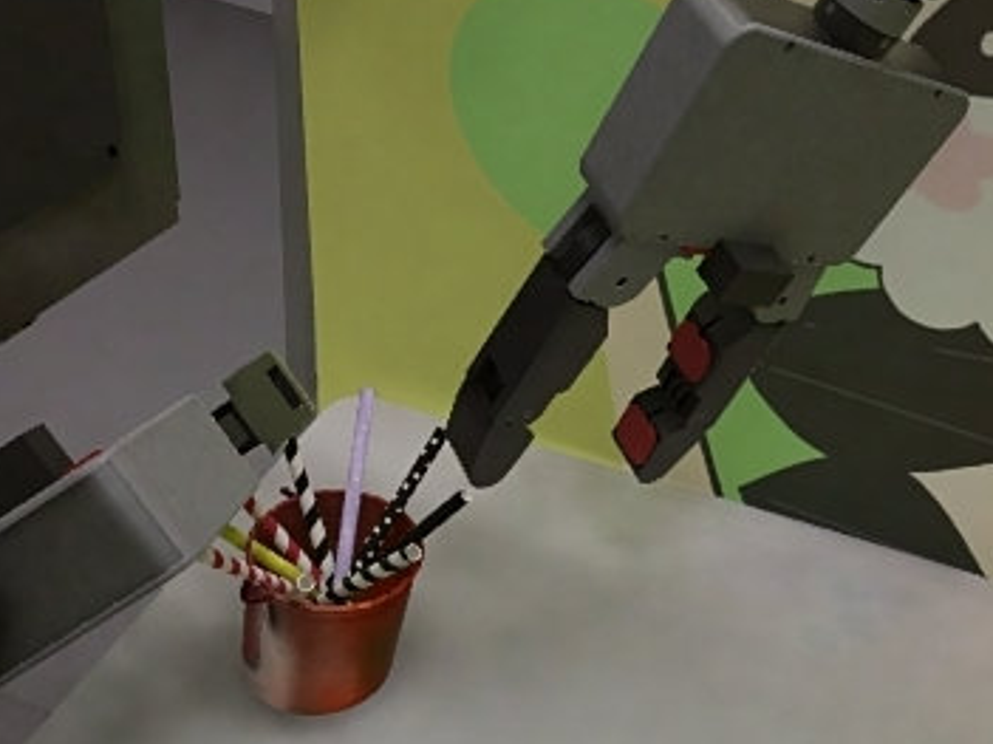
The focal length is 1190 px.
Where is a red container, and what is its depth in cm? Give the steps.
Position in the image: (287, 660)
Edges: (240, 657), (404, 621)
Apparent span = √((404 − 240)² + (657 − 621)²) = 168 px
True span ≈ 10.3 cm
Depth = focal length × true span / apparent span = 1190 × 10.3 / 168 = 73.0 cm
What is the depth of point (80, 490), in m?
0.370
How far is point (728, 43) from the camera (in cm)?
49.8
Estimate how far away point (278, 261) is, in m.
2.529
